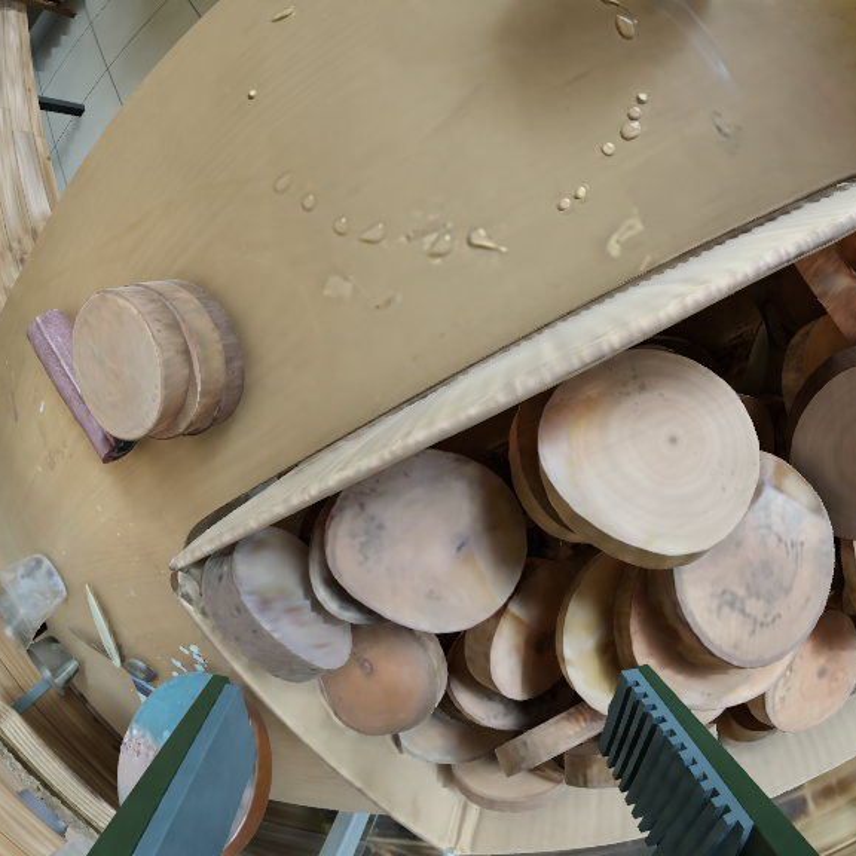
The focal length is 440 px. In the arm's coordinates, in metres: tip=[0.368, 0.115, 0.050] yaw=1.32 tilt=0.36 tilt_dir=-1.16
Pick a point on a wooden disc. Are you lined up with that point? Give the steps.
Wooden disc: at (410, 555)
Spot straight below the gripper: (486, 541)
Gap right in the picture ≈ -0.025 m
Gap up in the picture ≈ -0.003 m
Picture right, in the arm's axes = (cos(yaw), sin(yaw)) = (cos(1.32), sin(1.32)) = (0.248, 0.969)
Picture up, in the arm's axes = (-sin(yaw), cos(yaw)) = (-0.969, 0.248)
Move = gap right × picture right + gap up × picture up = -0.025 × (0.248, 0.969) + (-0.003) × (-0.969, 0.248) = (-0.003, -0.025) m
Target = tip + move = (0.368, 0.115) + (-0.003, -0.025) = (0.365, 0.090) m
Distance to move = √((-0.003)² + (-0.025)²) = 0.025 m
Lined up (within 0.02 m)? 0.025 ≥ 0.02, so no
